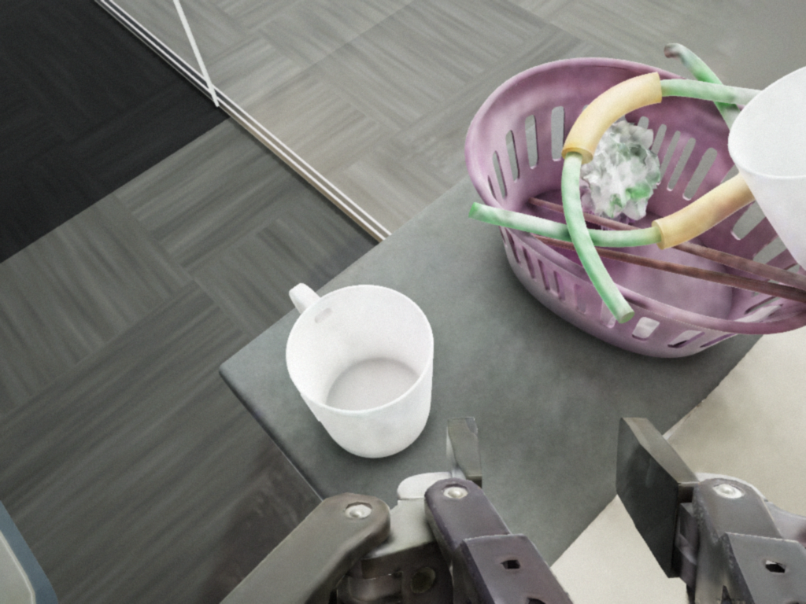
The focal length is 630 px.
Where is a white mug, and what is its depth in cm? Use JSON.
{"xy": [360, 399], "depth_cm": 38.7}
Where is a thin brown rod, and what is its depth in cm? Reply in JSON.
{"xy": [774, 289], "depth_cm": 31.9}
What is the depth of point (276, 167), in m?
1.285
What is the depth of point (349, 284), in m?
0.437
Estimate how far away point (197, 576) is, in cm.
89.2
